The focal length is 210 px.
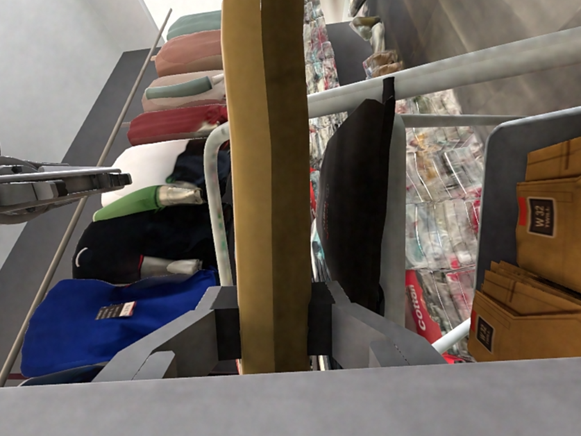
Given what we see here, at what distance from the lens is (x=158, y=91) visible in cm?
124.2

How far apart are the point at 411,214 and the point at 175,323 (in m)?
0.953

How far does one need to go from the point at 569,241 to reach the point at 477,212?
731 millimetres

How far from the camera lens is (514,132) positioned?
30.8 cm

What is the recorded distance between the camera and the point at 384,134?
157mm

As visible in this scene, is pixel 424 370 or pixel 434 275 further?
pixel 434 275

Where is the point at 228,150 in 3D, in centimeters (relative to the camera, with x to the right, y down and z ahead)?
(-33.9, -37.3, 106.9)

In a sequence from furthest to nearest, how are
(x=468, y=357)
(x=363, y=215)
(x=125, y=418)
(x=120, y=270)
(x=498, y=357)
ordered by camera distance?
(x=120, y=270) > (x=468, y=357) > (x=498, y=357) > (x=363, y=215) > (x=125, y=418)

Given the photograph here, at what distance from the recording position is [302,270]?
0.061 m

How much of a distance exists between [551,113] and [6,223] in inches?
27.16

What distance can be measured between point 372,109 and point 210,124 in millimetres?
1226

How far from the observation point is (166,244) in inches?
33.21

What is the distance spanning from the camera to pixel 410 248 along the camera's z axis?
31.90 inches

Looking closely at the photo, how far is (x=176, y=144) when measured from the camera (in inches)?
43.14

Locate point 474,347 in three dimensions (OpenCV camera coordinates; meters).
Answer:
(0.292, 0.203, 0.374)

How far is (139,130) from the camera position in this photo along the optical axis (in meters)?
1.166
